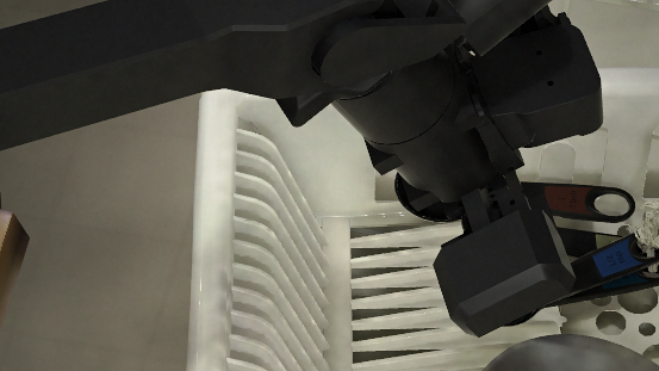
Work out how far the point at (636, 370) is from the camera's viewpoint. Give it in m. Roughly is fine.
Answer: 1.2
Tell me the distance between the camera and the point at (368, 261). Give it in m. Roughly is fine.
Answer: 1.3
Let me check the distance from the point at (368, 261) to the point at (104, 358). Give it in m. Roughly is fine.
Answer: 1.1
